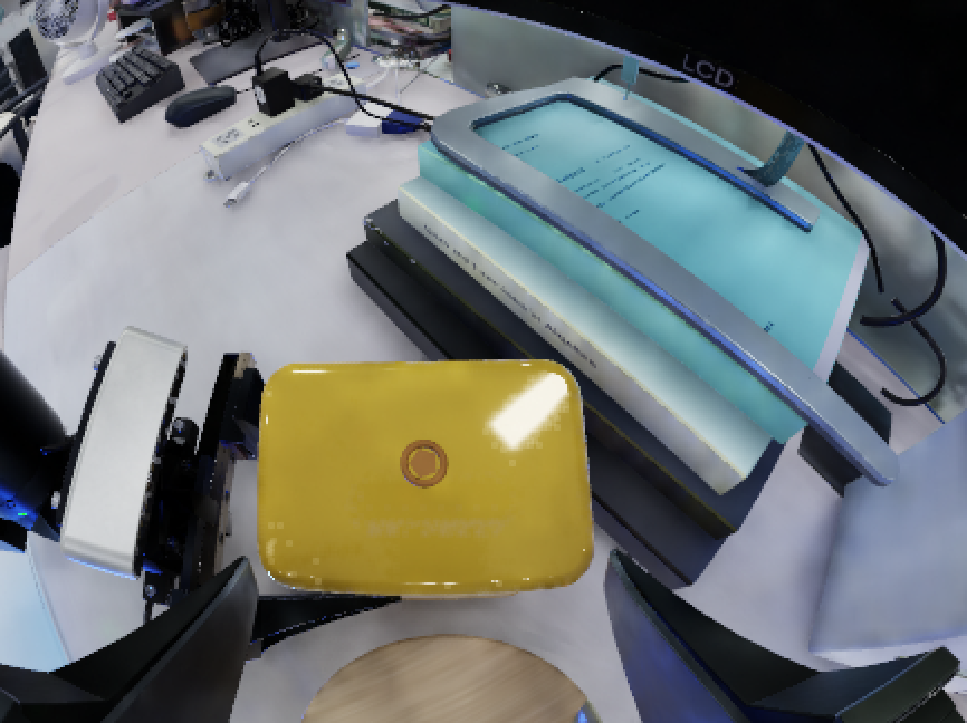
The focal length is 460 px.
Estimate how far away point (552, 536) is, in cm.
9.6
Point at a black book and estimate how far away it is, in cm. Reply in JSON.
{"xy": [443, 271], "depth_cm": 26.0}
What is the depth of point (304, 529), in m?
0.094
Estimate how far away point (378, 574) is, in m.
0.091
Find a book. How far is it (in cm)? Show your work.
Location: (490, 262)
Endpoints: (557, 350), (600, 300)
Size in the image = √((600 − 557)² + (350 − 300)²) = 66 px
True size ≈ 3.2 cm
Depth = focal length × true size ÷ size in the image = 460 × 3.2 ÷ 66 = 22.3 cm
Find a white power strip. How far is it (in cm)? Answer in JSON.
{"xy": [217, 150], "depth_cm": 37.3}
